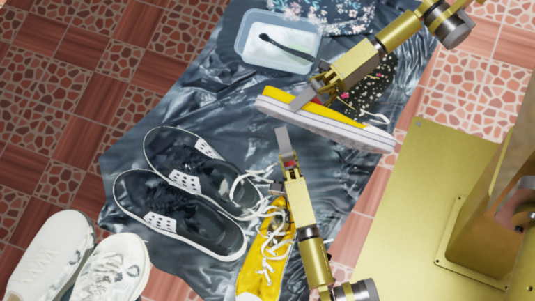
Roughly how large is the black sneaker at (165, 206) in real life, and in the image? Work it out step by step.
True size ≈ 33.7 cm
Edge pixels: (115, 179), (245, 250)
Apparent size = √((245 - 115)² + (250 - 179)²) = 148 px
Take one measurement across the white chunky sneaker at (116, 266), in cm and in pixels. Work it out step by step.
True size ≈ 13.7 cm
Edge pixels: (82, 266), (150, 266)
Apparent size = 150 - 82 = 68 px
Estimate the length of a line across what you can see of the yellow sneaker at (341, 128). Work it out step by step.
True size ≈ 29.4 cm
Edge pixels: (257, 96), (393, 149)
Apparent size = √((393 - 257)² + (149 - 96)²) = 146 px
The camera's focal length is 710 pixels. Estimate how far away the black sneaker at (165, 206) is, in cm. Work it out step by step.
Distance from the camera = focal length × true size / apparent size = 710 × 33.7 / 148 = 161.7 cm
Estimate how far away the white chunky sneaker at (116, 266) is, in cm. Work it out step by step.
Distance from the camera = focal length × true size / apparent size = 710 × 13.7 / 68 = 143.0 cm
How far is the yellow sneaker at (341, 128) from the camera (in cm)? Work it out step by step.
Distance from the camera = focal length × true size / apparent size = 710 × 29.4 / 146 = 143.0 cm
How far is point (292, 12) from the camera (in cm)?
175.8
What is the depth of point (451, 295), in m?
1.613
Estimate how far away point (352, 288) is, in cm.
128.6
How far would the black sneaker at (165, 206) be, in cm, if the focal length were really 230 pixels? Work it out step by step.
Distance from the camera = focal length × true size / apparent size = 230 × 33.7 / 148 = 52.4 cm
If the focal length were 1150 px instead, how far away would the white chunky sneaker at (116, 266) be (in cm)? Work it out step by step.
Distance from the camera = focal length × true size / apparent size = 1150 × 13.7 / 68 = 231.7 cm
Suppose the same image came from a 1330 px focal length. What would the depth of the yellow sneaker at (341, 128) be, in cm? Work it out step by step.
Distance from the camera = focal length × true size / apparent size = 1330 × 29.4 / 146 = 267.8 cm
